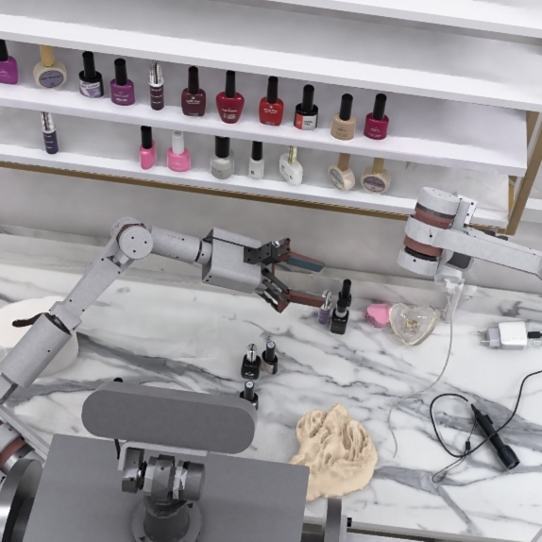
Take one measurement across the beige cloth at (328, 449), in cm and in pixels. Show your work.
True size ≈ 14.6 cm
Opposite edges: (309, 410), (350, 493)
Size in pixels = √((350 − 309)² + (493 − 410)²) = 93 px
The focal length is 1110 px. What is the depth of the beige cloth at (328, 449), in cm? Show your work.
Depth = focal length × true size ÷ size in pixels = 1110 × 14.6 ÷ 93 = 174.3 cm
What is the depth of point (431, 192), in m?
1.239
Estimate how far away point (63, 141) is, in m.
1.667
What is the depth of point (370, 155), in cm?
156.8
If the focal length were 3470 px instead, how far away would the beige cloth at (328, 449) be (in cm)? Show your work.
Depth = focal length × true size ÷ size in pixels = 3470 × 14.6 ÷ 93 = 544.8 cm
